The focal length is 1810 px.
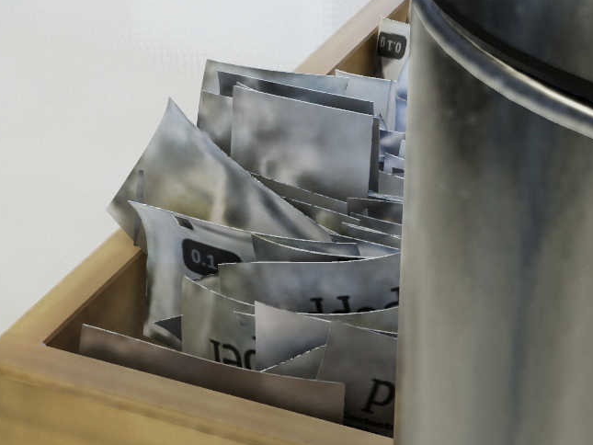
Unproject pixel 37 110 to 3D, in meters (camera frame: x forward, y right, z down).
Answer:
(0.487, -0.070, -0.030)

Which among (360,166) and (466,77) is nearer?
(466,77)

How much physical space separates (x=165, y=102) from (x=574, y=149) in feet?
1.272

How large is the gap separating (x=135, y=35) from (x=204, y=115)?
0.236 m

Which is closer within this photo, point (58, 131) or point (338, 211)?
point (338, 211)

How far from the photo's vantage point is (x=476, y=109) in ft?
0.376

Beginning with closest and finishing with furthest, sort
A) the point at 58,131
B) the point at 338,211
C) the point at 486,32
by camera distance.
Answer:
the point at 486,32, the point at 338,211, the point at 58,131

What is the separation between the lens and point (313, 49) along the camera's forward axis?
52.1 centimetres

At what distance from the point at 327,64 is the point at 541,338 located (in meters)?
0.250

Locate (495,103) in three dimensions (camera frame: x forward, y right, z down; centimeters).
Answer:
(11.2, 1.2, -0.7)

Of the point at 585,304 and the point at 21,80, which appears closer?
the point at 585,304

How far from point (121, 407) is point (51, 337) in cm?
2.1

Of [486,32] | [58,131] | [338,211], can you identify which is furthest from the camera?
[58,131]

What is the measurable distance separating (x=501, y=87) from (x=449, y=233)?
1.4 cm

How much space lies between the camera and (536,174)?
111mm

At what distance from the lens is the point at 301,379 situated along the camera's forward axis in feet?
0.849

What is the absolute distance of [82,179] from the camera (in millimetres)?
452

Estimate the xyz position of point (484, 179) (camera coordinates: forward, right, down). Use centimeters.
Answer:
(11.6, 1.2, -0.3)

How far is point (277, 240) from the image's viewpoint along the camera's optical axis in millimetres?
275

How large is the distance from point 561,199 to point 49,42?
42.9 centimetres

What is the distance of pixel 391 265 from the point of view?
26.1cm

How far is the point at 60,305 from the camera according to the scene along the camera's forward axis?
28.3 cm

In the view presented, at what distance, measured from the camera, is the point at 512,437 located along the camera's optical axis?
0.121 metres
